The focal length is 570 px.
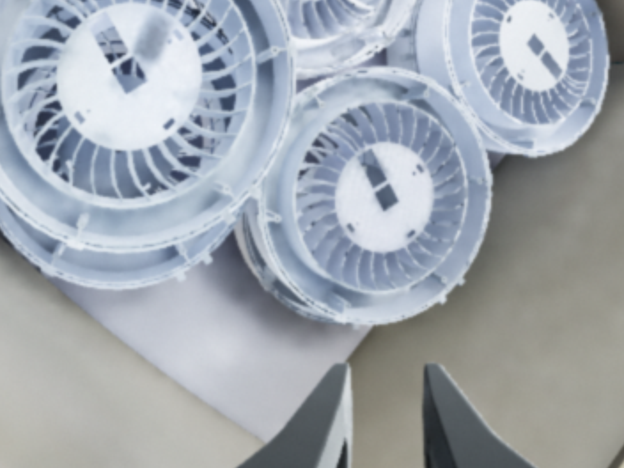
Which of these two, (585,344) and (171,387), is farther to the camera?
(171,387)

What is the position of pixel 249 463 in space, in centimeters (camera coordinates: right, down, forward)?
(-0.9, 3.0, 7.0)

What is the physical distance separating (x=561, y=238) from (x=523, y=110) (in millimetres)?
98

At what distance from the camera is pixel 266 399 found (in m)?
0.432

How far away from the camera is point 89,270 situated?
12.41 inches

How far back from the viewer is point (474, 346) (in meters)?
0.350

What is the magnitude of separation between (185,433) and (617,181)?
1.048 ft

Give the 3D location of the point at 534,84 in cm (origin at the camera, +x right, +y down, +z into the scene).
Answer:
(15.5, -10.6, 37.0)

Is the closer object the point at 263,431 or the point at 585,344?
the point at 585,344

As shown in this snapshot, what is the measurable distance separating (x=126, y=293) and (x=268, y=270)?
10.2cm

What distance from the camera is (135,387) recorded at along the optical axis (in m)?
0.325

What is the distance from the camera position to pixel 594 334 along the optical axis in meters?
0.280

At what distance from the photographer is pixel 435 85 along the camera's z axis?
34.5 cm

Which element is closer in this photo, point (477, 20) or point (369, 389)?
point (477, 20)

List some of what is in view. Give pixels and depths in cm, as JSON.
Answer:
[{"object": "round housing", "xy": [218, 187], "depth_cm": 27.2}]

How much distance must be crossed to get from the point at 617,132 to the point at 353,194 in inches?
8.26

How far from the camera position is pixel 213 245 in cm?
31.4

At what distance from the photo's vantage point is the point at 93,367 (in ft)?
0.972
